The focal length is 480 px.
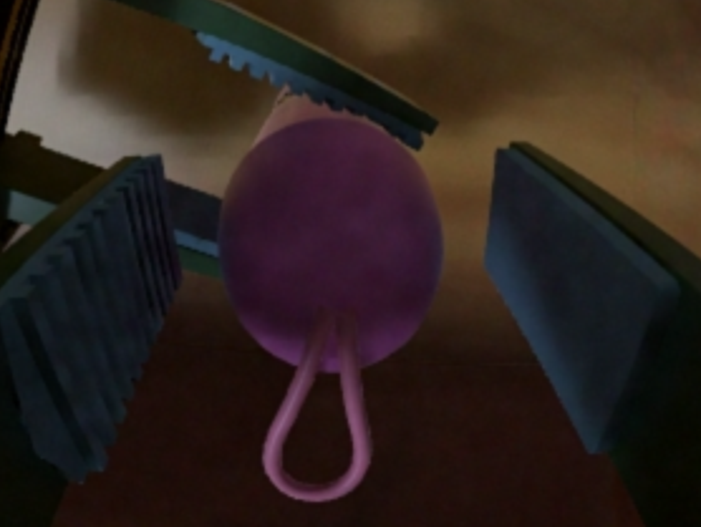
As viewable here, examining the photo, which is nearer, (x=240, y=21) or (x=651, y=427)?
(x=651, y=427)

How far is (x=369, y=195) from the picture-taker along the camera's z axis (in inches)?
2.27

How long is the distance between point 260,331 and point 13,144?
8.1 cm

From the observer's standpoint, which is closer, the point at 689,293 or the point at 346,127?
the point at 689,293

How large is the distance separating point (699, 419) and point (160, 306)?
7.4cm

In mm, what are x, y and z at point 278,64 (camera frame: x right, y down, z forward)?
(-12, -35, 78)

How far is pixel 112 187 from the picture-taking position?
2.33 inches

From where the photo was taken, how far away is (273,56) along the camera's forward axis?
77 mm

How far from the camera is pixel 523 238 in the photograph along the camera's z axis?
0.068 meters

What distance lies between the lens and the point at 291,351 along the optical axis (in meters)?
0.061

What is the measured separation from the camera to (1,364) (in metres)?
0.034

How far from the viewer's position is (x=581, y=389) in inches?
2.00

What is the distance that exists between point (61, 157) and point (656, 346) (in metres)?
0.118

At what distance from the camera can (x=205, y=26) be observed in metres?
0.072

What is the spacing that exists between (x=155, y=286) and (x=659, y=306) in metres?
0.068

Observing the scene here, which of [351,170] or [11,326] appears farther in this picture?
[351,170]

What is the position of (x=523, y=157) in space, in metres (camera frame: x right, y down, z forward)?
(0.027, -0.016, 0.071)

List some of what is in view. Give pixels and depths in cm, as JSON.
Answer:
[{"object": "purple bottle cap", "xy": [361, 260], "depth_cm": 5.5}]
